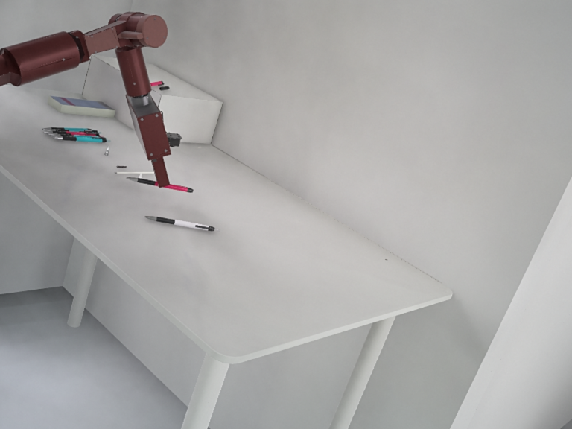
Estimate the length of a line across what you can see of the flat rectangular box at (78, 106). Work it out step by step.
Actual size ~ 17.1 cm
Opposite edges: (47, 103), (115, 111)
Size in the image = sqrt((115 - 47)**2 + (111 - 103)**2) = 68 px
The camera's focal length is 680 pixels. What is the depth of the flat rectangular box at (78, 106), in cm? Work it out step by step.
Distance = focal length * actual size / size in the image = 680 * 17.1 / 68 = 171.0 cm
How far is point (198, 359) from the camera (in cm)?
196.2
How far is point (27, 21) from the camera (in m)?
1.88
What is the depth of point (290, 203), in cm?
163.1
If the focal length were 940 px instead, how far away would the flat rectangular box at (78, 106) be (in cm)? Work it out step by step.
Distance = focal length * actual size / size in the image = 940 * 17.1 / 68 = 236.4 cm
